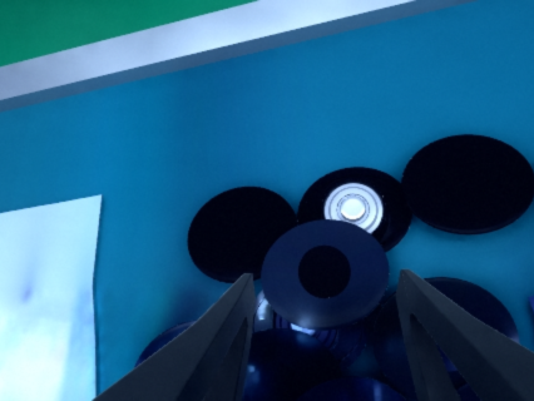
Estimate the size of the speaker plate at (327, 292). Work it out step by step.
True size ≈ 8.1 cm
Edges: (260, 275), (389, 275)
Size in the image = 389 - 260 = 129 px
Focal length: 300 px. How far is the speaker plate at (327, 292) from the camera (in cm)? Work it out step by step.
Depth = focal length · true size / size in the image = 300 · 8.1 / 129 = 18.8 cm
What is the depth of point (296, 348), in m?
0.17
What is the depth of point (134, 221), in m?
0.24
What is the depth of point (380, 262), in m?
0.19
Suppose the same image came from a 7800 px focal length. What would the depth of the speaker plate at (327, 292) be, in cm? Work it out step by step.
Depth = focal length · true size / size in the image = 7800 · 8.1 / 129 = 489.8 cm
